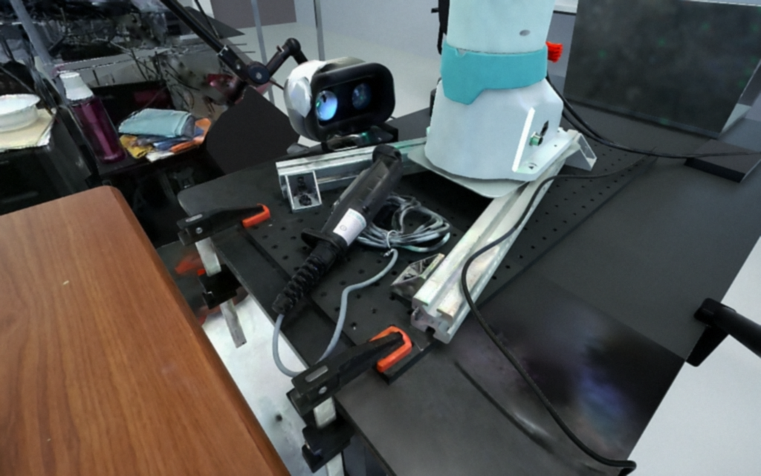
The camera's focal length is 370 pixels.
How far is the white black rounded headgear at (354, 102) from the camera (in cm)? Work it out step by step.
Actual size ~ 16.7 cm
Edges: (286, 109), (395, 98)
Size in pixels = sqrt((395 - 286)**2 + (109 - 98)**2) = 110 px
Depth = focal length * actual size / size in pixels = 370 * 16.7 / 110 = 56.2 cm
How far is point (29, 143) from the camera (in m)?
1.07
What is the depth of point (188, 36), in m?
1.28
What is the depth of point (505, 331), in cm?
35.5
